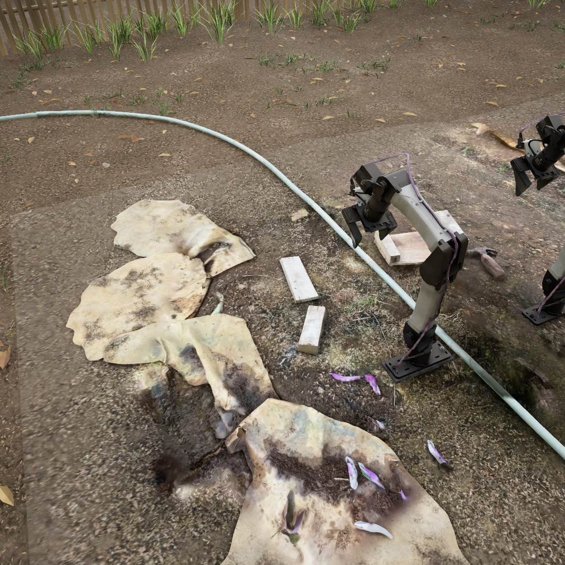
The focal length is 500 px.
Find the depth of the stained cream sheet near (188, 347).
1.6 meters
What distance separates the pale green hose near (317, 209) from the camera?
2.2 meters
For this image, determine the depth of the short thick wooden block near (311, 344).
1.6 meters
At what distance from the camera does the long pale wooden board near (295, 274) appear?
1.9 meters
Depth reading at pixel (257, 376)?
1.6 meters
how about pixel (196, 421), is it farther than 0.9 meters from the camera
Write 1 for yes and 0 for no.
1
